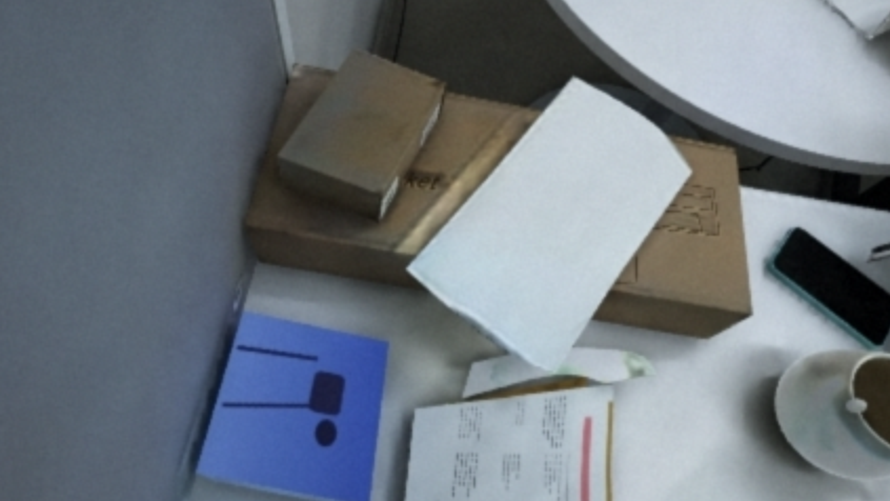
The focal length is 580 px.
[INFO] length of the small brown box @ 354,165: 13.8 cm
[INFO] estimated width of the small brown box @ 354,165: 9.4 cm
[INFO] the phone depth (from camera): 61.4 cm
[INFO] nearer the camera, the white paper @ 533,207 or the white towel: the white paper
